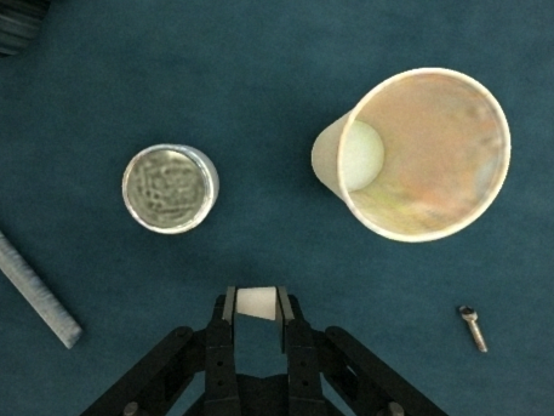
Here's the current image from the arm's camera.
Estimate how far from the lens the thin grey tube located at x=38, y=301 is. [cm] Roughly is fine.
I'd estimate 18 cm.

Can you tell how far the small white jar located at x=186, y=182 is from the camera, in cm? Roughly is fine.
16 cm, roughly.

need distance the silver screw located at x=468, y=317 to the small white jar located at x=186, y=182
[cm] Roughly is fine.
Looks like 25 cm.

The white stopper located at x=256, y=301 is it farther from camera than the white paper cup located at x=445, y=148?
yes

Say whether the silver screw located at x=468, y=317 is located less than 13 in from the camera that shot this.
yes

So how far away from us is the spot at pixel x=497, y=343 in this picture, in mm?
Maybe 255 mm.

